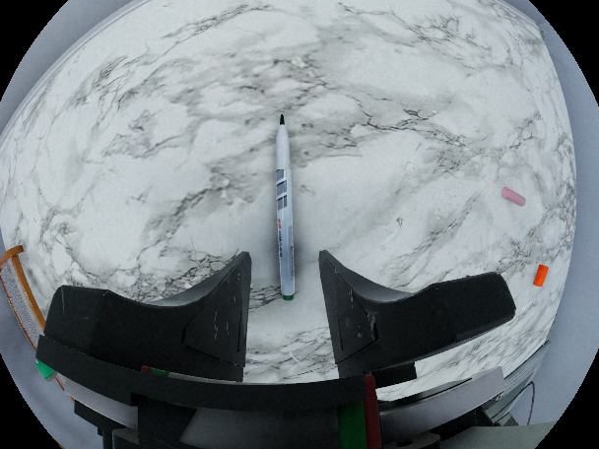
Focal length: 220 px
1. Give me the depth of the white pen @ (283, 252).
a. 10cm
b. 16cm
b
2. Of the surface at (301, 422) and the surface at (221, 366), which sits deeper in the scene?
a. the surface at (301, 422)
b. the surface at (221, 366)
b
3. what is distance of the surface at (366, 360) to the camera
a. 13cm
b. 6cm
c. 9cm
b
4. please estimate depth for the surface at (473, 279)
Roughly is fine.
3cm
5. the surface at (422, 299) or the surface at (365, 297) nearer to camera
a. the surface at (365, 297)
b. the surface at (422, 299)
b
